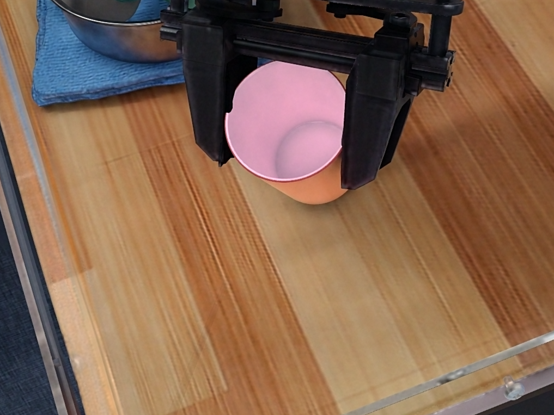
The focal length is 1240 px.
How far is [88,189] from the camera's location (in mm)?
480

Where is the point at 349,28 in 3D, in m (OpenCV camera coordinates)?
(0.030, -0.074, 0.513)

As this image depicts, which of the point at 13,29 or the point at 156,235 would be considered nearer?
the point at 156,235

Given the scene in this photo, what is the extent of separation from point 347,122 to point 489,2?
14.3cm

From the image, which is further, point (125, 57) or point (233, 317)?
point (125, 57)

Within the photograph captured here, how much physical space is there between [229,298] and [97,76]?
12.0cm

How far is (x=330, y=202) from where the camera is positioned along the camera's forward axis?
0.458 meters

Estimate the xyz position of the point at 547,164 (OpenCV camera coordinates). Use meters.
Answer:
(0.099, -0.016, 0.454)

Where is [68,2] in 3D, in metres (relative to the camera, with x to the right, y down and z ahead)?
(-0.089, -0.087, 0.531)

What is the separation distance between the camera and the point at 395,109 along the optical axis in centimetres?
39.0

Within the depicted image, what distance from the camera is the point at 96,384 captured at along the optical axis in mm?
424

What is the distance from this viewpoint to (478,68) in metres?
0.489

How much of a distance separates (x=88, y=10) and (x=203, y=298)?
0.157 meters

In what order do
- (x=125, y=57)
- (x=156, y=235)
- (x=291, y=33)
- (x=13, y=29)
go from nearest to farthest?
(x=291, y=33), (x=156, y=235), (x=125, y=57), (x=13, y=29)

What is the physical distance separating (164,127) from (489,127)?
0.127 m

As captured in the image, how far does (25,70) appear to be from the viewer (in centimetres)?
52.6

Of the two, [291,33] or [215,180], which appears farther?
[215,180]

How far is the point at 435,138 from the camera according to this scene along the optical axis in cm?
47.0

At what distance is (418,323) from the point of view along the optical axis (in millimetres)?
421

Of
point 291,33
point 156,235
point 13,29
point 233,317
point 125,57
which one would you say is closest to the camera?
point 291,33

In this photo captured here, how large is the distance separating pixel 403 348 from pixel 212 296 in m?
0.072

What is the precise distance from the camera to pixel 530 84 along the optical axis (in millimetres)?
480

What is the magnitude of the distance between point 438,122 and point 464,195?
0.037 m
